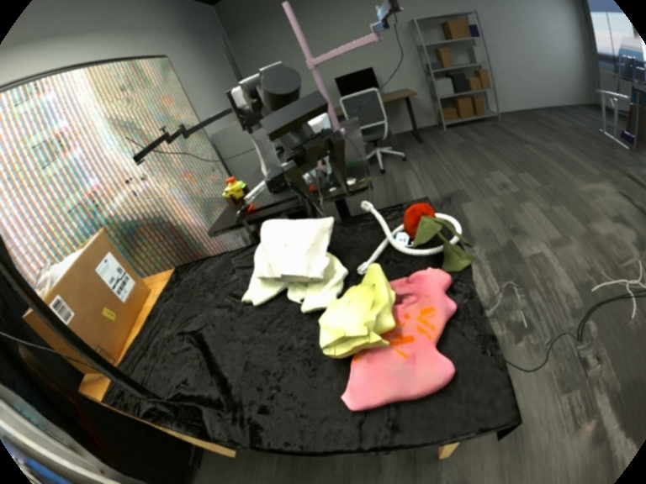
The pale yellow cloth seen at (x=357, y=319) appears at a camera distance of 358 mm.
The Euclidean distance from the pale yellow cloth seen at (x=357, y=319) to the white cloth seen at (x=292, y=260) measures 224 mm.
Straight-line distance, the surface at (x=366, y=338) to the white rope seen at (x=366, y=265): 225 mm.
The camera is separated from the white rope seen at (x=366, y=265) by 545 mm.
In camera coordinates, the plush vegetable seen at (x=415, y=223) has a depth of 520 mm.
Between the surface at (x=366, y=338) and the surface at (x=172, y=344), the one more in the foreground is the surface at (x=366, y=338).
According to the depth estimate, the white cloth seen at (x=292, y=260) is 538 mm from the camera.
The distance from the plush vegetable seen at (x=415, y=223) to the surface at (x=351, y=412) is 380 mm.
